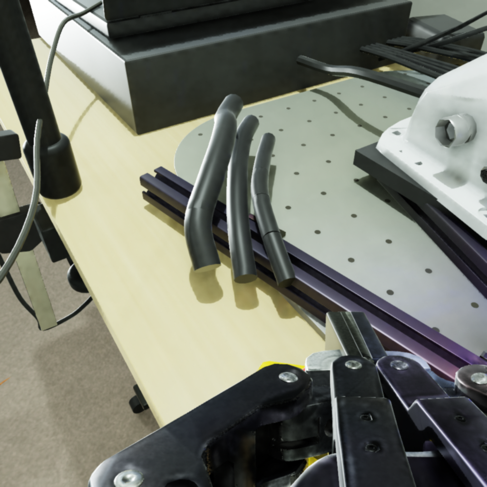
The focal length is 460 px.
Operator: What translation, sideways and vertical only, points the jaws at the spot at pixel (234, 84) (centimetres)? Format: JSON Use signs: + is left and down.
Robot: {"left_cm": 5.7, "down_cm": -13.2}
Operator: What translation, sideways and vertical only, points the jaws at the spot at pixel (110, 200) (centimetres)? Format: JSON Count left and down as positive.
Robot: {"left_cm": 16.6, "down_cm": -1.4}
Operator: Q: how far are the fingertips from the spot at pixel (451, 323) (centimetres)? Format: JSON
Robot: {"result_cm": 17.3}
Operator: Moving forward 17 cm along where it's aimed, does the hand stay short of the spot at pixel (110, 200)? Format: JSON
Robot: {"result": true}
